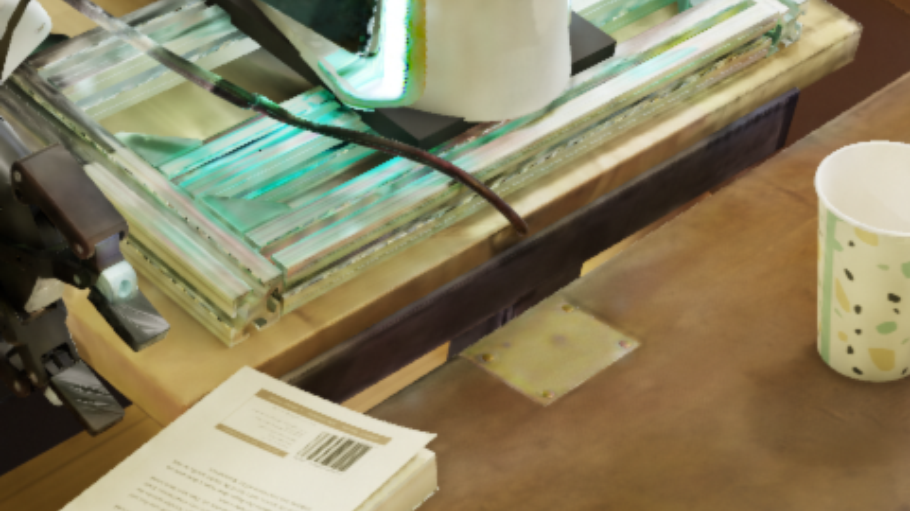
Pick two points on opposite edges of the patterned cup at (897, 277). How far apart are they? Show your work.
Physical size ≈ 13.0 cm
Endpoints: (897, 141), (897, 378)
Size in pixels = 378 − 141 = 237 px
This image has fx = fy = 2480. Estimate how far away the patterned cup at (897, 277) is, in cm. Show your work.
Distance = focal length × physical size / size in pixels = 2480 × 13.0 / 237 = 136.0 cm
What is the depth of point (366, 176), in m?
1.437
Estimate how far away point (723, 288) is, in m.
1.435
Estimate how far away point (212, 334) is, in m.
1.378
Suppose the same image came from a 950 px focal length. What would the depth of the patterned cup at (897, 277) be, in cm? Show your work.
Distance = focal length × physical size / size in pixels = 950 × 13.0 / 237 = 52.1 cm
